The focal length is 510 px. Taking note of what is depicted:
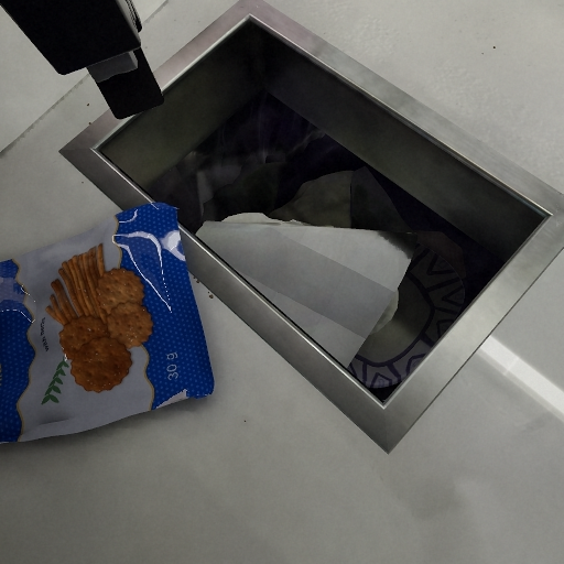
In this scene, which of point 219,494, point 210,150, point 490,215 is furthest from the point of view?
point 210,150

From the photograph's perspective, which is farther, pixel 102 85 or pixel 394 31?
pixel 394 31

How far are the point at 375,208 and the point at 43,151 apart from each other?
32.6 centimetres

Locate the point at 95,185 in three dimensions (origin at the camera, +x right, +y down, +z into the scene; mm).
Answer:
(-125, -64, 342)

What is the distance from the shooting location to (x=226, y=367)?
0.958 ft

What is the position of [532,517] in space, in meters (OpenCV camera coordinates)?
(0.123, 0.116, 0.253)

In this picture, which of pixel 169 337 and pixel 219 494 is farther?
pixel 169 337

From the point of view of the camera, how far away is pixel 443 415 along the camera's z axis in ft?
0.90

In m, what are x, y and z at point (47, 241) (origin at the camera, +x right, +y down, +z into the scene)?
(-0.151, -0.026, 0.331)

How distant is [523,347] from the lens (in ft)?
0.93

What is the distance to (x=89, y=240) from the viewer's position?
12.40 inches

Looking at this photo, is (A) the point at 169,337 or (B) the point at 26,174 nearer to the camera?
(A) the point at 169,337

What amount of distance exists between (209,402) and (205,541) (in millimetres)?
69

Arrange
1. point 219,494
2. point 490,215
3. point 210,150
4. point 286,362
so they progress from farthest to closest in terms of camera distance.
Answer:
point 210,150 > point 490,215 > point 286,362 > point 219,494

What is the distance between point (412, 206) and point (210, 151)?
26.2 centimetres

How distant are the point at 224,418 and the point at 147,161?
0.725 ft

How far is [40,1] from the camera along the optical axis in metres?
0.13

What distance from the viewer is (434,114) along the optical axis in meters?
0.34

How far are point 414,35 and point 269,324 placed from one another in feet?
0.77

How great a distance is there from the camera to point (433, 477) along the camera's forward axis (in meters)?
0.26

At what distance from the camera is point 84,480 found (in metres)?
0.28

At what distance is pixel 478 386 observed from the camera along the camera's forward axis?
0.908ft

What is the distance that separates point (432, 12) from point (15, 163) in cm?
31.3
